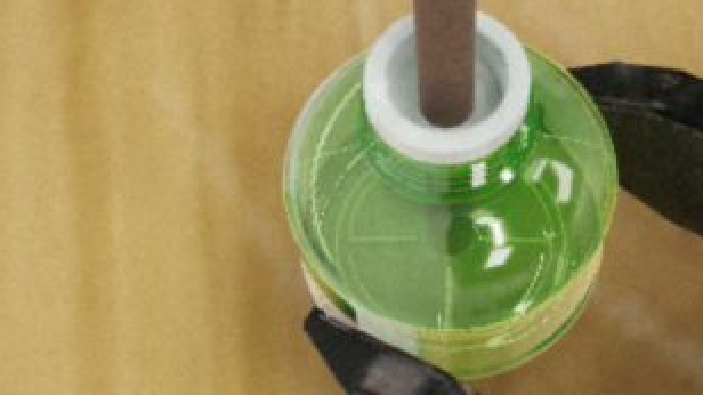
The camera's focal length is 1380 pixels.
The spot at pixel (201, 19) appears at a camera distance of 26.5 cm.
In camera coordinates, the spot at pixel (28, 97) has a depth of 26.1 cm.
The green liquid bottle near (391, 170) appears at a camera distance of 17.1 cm.
The spot at pixel (293, 117) lies at roughly 25.4 cm from the camera.
Measured from the camera, the spot at pixel (44, 309) is 24.2 cm away.
Along the camera's viewing axis, the spot at pixel (439, 83) is 16.0 cm out.
The depth at the spot at pixel (128, 265) is 24.4 cm.
